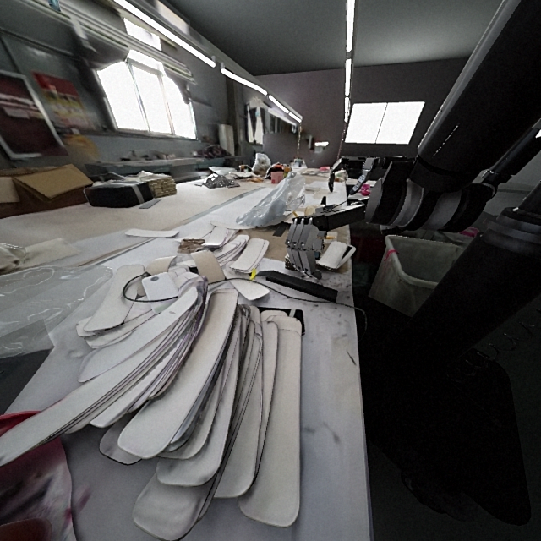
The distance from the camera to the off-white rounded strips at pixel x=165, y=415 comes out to 22.0 cm.
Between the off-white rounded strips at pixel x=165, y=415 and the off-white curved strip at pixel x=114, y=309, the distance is 34.6 cm.
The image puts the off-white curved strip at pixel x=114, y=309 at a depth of 43.2 cm.
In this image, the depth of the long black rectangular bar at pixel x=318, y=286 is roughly 53.1 cm.
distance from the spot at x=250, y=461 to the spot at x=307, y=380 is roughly 15.8 cm
